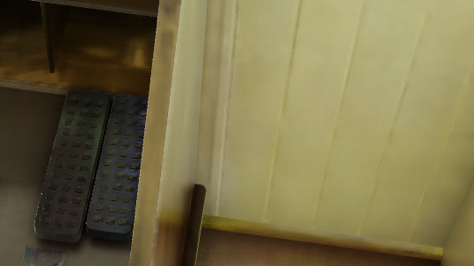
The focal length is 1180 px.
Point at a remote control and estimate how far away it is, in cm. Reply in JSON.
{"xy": [76, 168], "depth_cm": 120.1}
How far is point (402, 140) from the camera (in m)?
1.81
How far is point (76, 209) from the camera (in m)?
1.18
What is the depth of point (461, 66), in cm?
163.6
